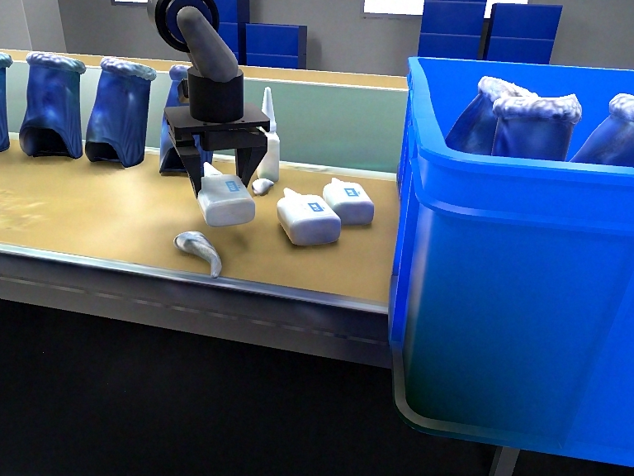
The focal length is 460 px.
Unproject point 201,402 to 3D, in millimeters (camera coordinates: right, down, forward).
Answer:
(-343, 488, 1376)

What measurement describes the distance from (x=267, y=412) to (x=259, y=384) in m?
0.117

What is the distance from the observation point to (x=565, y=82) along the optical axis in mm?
707

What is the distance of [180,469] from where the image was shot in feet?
3.852

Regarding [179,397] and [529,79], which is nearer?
[529,79]

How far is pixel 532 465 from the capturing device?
4.031ft

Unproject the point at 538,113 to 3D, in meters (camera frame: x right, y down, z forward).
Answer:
(0.219, -0.123, 0.460)

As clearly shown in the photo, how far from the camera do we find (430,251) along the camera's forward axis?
9.81 inches

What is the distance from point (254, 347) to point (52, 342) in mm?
690

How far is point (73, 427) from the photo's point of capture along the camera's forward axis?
1.277 meters

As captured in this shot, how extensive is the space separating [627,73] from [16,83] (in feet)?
5.495

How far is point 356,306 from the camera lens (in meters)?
0.427

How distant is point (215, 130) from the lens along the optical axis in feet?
1.569

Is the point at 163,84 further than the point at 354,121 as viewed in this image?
Yes

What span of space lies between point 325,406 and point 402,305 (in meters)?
1.134

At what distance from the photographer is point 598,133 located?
0.520 metres

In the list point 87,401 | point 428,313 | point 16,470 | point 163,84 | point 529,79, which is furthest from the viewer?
point 163,84
